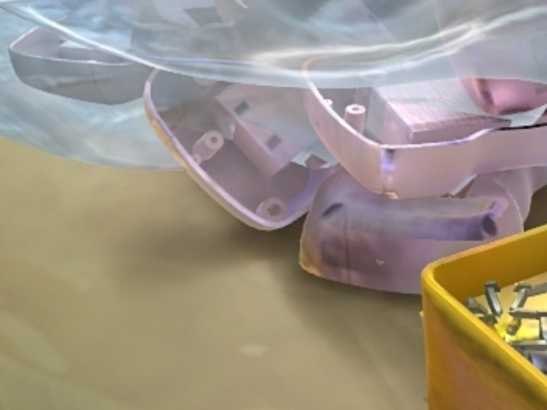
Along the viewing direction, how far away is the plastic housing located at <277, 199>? 310 mm.
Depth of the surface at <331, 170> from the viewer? 316 mm.
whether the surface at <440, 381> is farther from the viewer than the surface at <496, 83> No.
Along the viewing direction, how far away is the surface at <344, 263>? 283 mm.
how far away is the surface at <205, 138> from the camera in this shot 307 mm.
